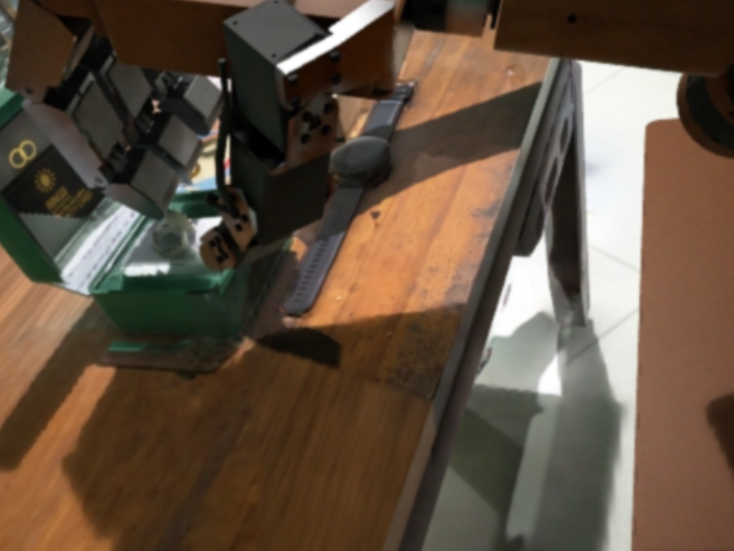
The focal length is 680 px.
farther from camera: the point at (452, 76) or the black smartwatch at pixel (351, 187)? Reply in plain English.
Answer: Between the point at (452, 76) and the black smartwatch at pixel (351, 187), the object deeper in the scene is the point at (452, 76).
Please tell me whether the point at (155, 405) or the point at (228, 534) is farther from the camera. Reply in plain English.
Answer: Of the point at (155, 405) and the point at (228, 534), the more distant from the viewpoint is the point at (155, 405).
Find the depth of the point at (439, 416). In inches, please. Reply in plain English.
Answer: From where the picture was taken, the point at (439, 416) is about 13.3 in away.
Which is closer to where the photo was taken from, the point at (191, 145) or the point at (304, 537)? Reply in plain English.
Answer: Out of the point at (191, 145) and the point at (304, 537), closest to the camera is the point at (304, 537).
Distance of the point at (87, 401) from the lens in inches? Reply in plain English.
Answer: The camera sees the point at (87, 401) at a depth of 15.3 in.
